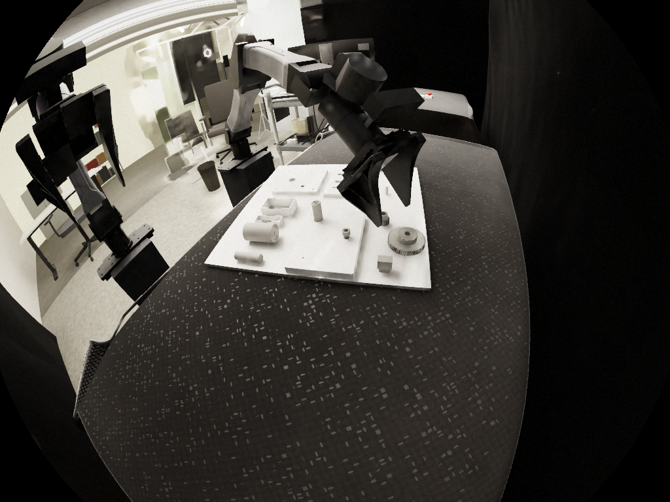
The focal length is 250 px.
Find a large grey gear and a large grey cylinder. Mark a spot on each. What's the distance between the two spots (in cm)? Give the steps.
Large grey gear: pixel (400, 241), depth ≈ 37.8 cm
Large grey cylinder: pixel (263, 234), depth ≈ 40.4 cm
Gap in the image plane ≈ 22.5 cm
Depth gap = 40.4 - 37.8 = 2.6 cm
Total distance = √(gap in the image plane² + depth gap²) = √(22.5² + 2.6²) = 22.6 cm
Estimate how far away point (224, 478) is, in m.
0.166
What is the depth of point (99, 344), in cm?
27.0
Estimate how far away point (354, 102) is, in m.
0.292
